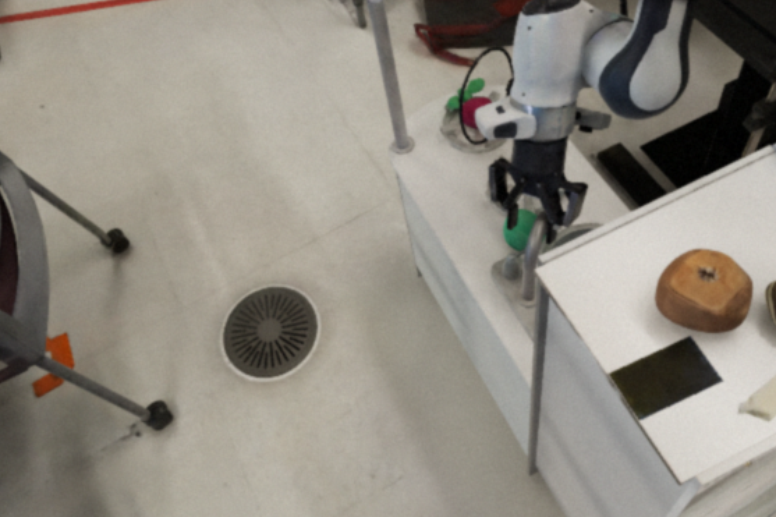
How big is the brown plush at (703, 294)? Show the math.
Real size: about 7.5 cm
Edge pixels: (696, 330), (712, 250)
Size in pixels = sqrt((712 - 696)^2 + (330 - 250)^2) = 82 px
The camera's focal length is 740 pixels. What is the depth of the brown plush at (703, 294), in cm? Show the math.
Distance from the camera = focal length * real size / size in pixels = 740 * 7.5 / 82 = 67.7 cm
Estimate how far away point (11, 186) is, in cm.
151.2
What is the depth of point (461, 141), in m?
1.36
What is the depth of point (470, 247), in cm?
123.9
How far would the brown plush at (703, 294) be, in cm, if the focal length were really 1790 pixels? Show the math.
Distance from the camera = focal length * real size / size in pixels = 1790 * 7.5 / 82 = 163.7 cm
